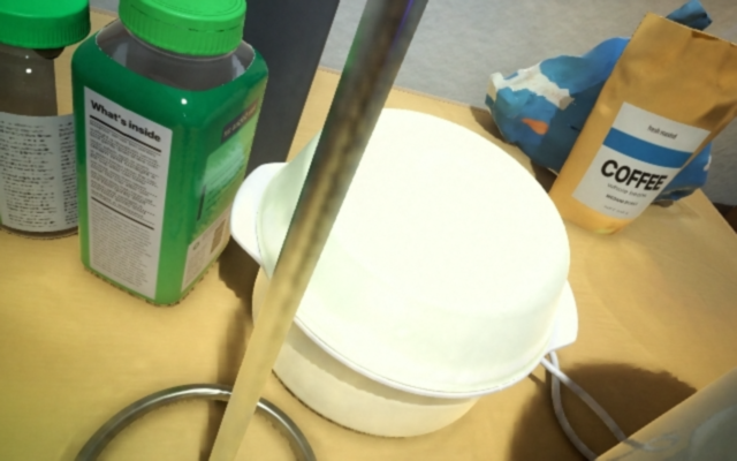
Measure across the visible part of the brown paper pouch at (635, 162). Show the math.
Real span: about 22.1 cm
Endpoints: (596, 233), (707, 33)
Span in the image = sqrt((707 - 596)^2 + (233 - 33)^2) = 229 px
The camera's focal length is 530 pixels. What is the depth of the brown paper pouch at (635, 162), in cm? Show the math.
Depth = focal length * real span / span in the image = 530 * 22.1 / 229 = 51.1 cm
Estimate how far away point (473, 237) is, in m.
0.280
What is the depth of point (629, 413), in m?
0.430
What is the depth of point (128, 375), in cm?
31.5
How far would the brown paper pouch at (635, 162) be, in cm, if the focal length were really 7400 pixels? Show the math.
Depth = focal length * real span / span in the image = 7400 * 22.1 / 229 = 714.1 cm
